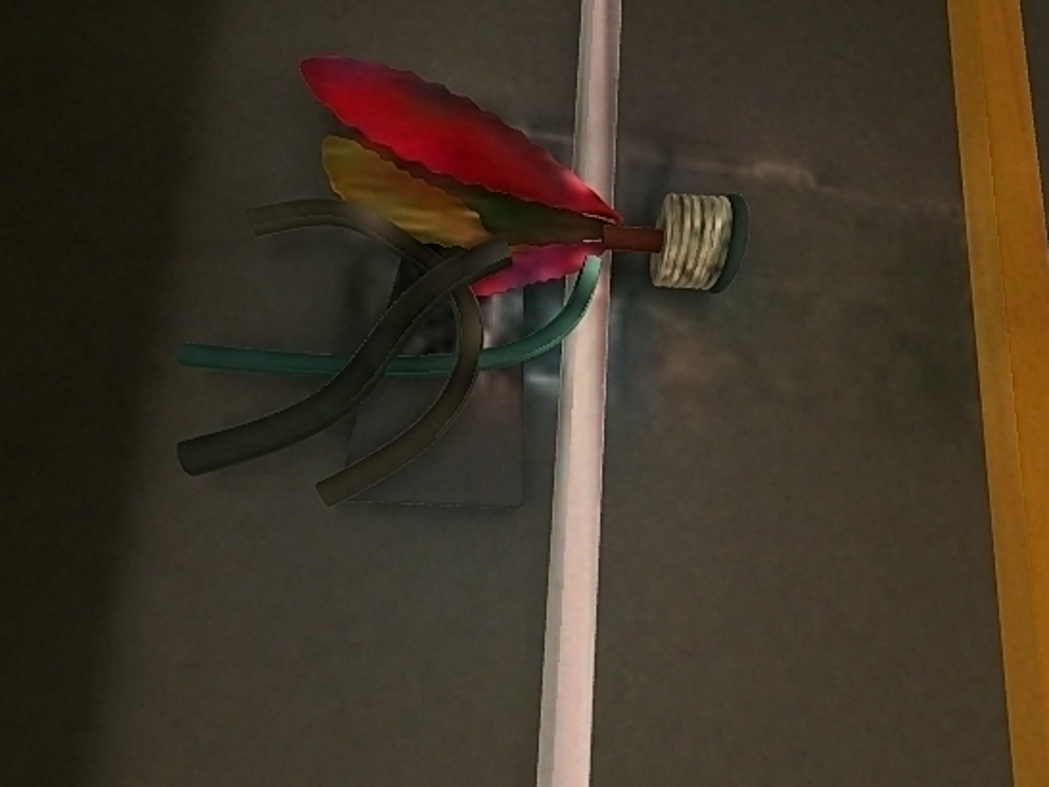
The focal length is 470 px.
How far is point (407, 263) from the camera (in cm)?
20.3
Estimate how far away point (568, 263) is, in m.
0.207
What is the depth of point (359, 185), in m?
0.198
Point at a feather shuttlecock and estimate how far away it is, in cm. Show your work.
Location: (522, 190)
Edges: (324, 138), (726, 288)
Size in the image = √((726 − 324)² + (288 − 138)²) = 429 px
True size ≈ 18.3 cm
Distance = focal length × true size ÷ size in the image = 470 × 18.3 ÷ 429 = 20.0 cm
